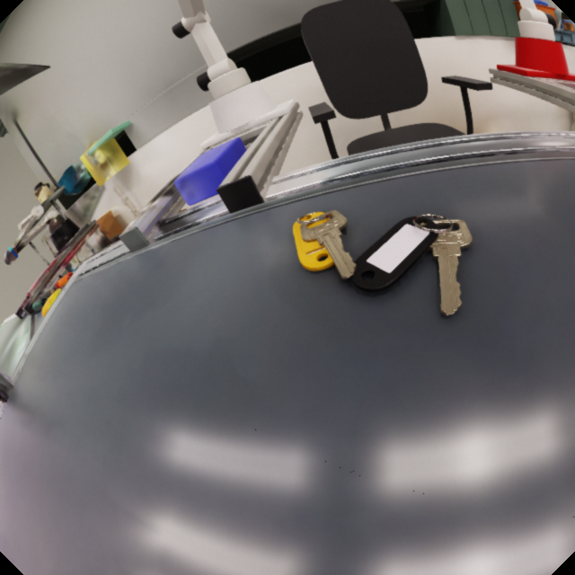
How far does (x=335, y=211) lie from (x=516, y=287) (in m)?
0.095

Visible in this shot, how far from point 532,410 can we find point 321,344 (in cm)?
7.5

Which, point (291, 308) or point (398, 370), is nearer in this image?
point (398, 370)

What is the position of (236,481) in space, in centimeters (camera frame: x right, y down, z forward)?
(-1.6, 6.2, 6.9)

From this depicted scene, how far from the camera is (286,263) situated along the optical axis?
0.438 ft

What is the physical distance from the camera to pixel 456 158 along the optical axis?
0.151 meters

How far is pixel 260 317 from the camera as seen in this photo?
11.5 centimetres

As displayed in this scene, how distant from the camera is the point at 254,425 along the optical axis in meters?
0.082

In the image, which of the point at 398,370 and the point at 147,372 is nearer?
the point at 398,370

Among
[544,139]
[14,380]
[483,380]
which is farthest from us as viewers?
[14,380]

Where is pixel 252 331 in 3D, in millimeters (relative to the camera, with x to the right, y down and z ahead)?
(-15, 18, 112)

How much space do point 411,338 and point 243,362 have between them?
2.49 inches

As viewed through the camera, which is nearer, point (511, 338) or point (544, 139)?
point (511, 338)

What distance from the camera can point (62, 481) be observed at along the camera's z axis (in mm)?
85

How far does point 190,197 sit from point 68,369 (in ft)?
0.684

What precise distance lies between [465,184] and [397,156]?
65 mm

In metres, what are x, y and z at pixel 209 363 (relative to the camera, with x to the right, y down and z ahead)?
(-0.033, 0.032, 0.108)

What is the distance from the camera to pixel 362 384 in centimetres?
7.8

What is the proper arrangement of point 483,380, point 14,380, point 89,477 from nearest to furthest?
point 483,380 → point 89,477 → point 14,380

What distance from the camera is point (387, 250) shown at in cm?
10.7

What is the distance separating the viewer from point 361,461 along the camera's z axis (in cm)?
6.2

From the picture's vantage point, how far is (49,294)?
1.386 feet

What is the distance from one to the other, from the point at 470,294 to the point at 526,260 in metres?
0.033
